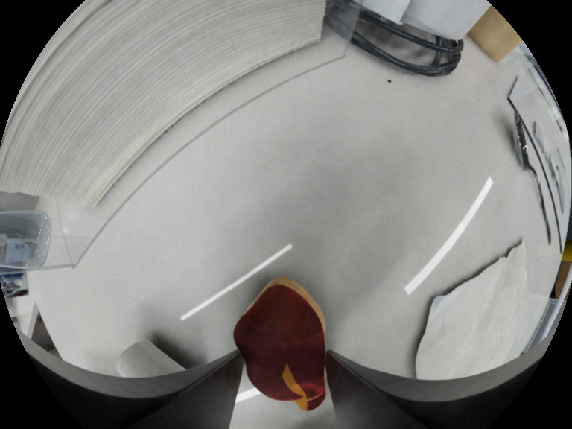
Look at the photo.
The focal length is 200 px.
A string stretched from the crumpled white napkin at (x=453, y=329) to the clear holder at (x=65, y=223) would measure 0.350 m.
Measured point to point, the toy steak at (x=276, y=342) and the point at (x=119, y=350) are 0.150 m apart.
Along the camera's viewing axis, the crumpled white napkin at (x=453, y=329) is 0.099 m out.
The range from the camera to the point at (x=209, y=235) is 0.113 m.
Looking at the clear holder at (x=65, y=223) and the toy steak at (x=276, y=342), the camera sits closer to the toy steak.
